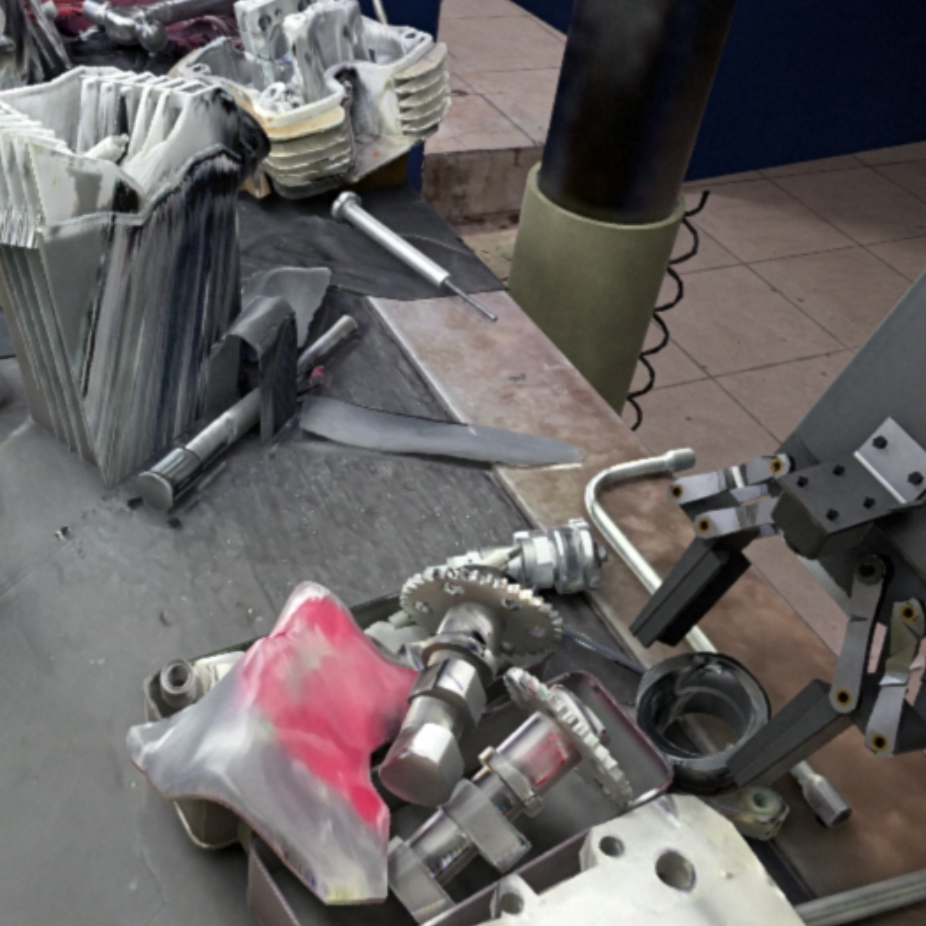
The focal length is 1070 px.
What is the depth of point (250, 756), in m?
0.386
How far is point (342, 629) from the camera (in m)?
0.437
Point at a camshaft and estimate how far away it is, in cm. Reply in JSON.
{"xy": [567, 734], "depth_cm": 40.5}
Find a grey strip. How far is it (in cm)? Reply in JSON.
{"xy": [483, 439], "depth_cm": 63.6}
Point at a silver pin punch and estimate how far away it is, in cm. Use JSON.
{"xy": [379, 233], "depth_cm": 77.8}
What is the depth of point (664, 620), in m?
0.455
